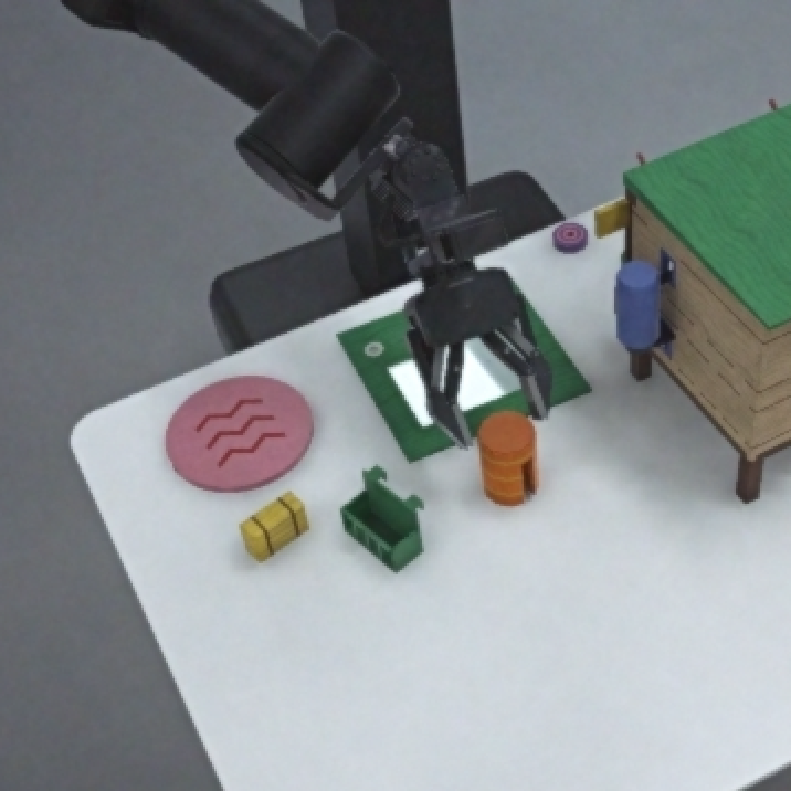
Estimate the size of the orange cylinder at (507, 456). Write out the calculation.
True span ≈ 8.0 cm
Opposite edges: (505, 411), (511, 505)
Apparent span = √((511 - 505)² + (505 - 411)²) = 94 px
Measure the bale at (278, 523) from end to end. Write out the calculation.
True span ≈ 5.7 cm
Opposite edges: (245, 546), (304, 507)
Apparent span = √((304 - 245)² + (546 - 507)²) = 71 px
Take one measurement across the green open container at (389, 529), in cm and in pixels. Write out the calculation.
True span ≈ 7.1 cm
Opposite edges: (357, 494), (424, 549)
Apparent span = √((424 - 357)² + (549 - 494)²) = 87 px
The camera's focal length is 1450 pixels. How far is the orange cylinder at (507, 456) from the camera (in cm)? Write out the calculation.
Distance = focal length · true span / apparent span = 1450 · 8.0 / 94 = 123.4 cm
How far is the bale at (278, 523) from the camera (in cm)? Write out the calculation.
Distance = focal length · true span / apparent span = 1450 · 5.7 / 71 = 116.4 cm
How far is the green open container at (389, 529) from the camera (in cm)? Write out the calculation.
Distance = focal length · true span / apparent span = 1450 · 7.1 / 87 = 118.3 cm
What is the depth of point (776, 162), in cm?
112.8
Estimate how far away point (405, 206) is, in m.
1.163
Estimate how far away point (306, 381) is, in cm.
131.3
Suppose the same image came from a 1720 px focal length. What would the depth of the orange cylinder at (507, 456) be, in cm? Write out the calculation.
Distance = focal length · true span / apparent span = 1720 · 8.0 / 94 = 146.4 cm
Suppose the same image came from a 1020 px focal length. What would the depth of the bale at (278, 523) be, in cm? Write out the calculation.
Distance = focal length · true span / apparent span = 1020 · 5.7 / 71 = 81.9 cm
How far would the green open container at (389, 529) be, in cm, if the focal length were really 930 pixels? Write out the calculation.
Distance = focal length · true span / apparent span = 930 · 7.1 / 87 = 75.9 cm
